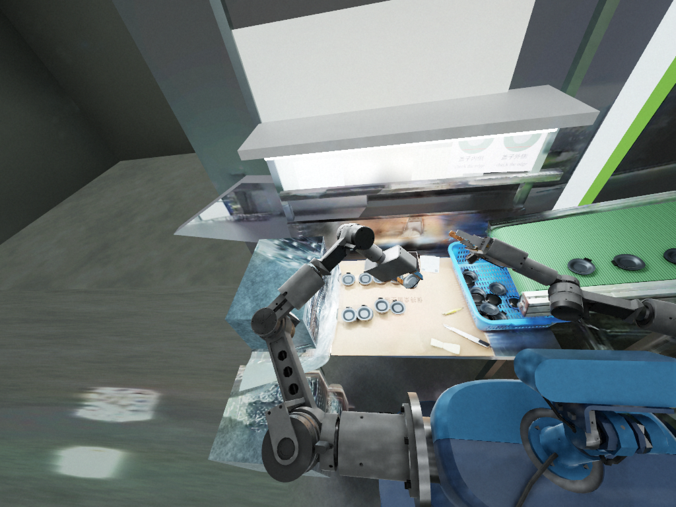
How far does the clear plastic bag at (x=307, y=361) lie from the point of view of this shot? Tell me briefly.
Close to 93.0 centimetres.
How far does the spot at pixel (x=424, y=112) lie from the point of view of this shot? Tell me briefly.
Close to 73.7 centimetres.
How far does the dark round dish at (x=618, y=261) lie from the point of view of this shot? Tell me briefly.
Close to 75.2 centimetres.
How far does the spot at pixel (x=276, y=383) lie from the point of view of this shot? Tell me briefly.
Close to 106.8 centimetres.
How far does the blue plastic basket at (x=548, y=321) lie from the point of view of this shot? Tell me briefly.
Close to 79.9 centimetres.
